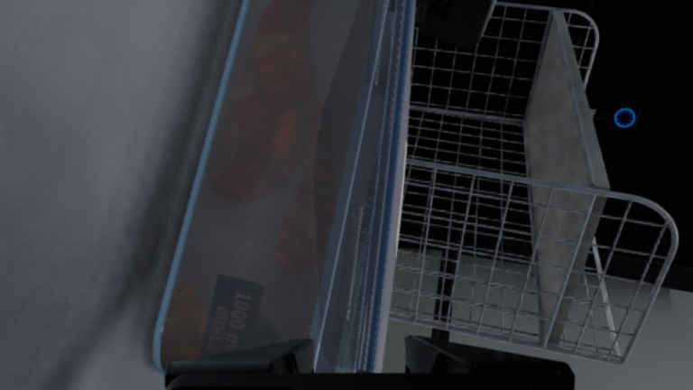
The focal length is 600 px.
The scene depth at the blue rimmed clip lid @ (x=369, y=197) is 0.7 feet.
The camera is separated from the surface at (x=411, y=121) by 6.0 feet.
The surface at (x=491, y=52) lies at roughly 5.5 feet from the camera.
The straight-line distance between the surface at (x=603, y=242) and the blue rimmed clip lid @ (x=369, y=197) is 5.2 feet.
From the viewpoint of this photo, the surface at (x=558, y=33) is 2.0 feet away.
